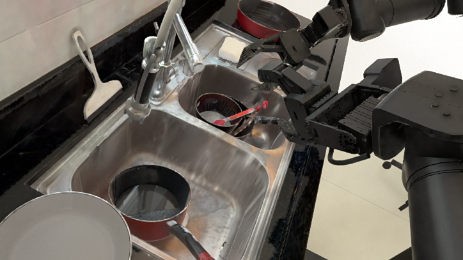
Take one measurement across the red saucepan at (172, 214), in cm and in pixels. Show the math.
Actual span ≈ 14.7 cm
Opposite edges: (160, 239), (189, 184)
Span in the image = √((189 − 160)² + (239 − 184)²) = 62 px
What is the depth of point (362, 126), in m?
0.378
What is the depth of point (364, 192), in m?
2.080
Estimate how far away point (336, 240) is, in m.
1.767
